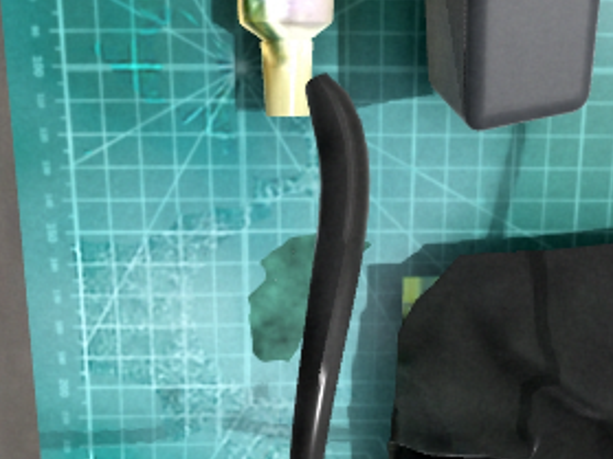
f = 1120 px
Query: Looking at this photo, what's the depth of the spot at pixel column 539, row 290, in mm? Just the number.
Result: 319
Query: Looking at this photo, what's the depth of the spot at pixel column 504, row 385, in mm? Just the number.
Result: 324
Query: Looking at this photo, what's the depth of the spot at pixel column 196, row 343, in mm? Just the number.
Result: 345
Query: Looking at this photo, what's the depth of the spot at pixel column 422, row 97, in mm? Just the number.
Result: 324
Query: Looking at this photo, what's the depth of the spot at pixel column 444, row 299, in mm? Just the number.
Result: 320
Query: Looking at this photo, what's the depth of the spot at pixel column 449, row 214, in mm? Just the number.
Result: 335
